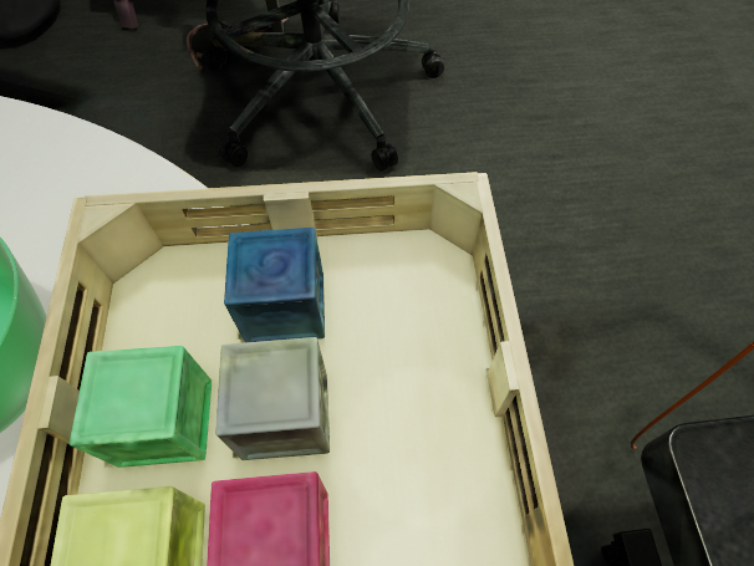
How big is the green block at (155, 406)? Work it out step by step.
Real span ≈ 7.5 cm
Endpoints: (75, 406), (209, 406)
Apparent span = 209 − 75 = 134 px
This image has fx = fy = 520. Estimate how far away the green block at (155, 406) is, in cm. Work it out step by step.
Distance = focal length × real span ÷ apparent span = 520 × 7.5 ÷ 134 = 29.1 cm
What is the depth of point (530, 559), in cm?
29.9
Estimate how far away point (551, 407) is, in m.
1.14
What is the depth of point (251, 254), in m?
0.33
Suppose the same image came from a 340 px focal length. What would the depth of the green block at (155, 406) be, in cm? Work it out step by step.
Distance = focal length × real span ÷ apparent span = 340 × 7.5 ÷ 134 = 19.0 cm
